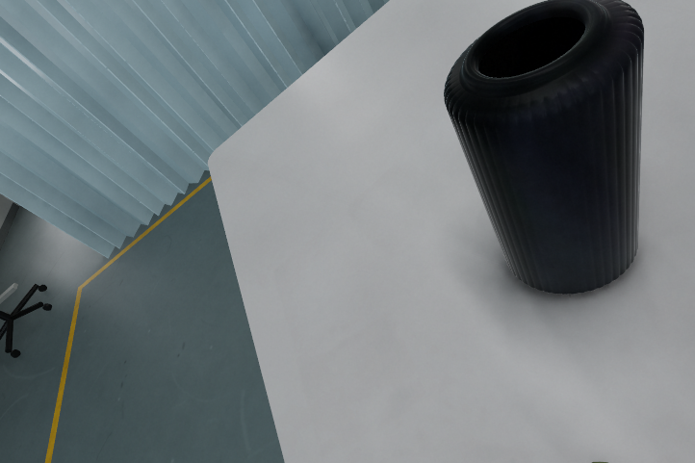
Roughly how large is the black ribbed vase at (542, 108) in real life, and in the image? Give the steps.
True span ≈ 20.0 cm
Edges: (537, 289), (546, 1)
Span in pixels = √((546 - 537)² + (289 - 1)²) = 288 px
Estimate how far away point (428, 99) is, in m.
0.55
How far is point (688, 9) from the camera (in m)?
0.39
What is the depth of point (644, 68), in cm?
38.7
